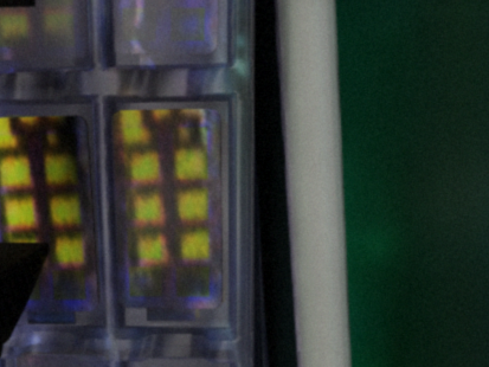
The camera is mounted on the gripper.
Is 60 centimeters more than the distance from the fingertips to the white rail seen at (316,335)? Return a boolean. True
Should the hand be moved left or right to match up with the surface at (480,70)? right
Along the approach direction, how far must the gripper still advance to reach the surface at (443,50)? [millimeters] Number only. 117
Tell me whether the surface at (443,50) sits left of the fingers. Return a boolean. False
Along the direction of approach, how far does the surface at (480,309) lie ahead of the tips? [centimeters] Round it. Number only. 12
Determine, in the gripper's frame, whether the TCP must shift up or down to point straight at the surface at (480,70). up
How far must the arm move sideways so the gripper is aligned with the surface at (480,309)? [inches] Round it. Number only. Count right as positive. 11
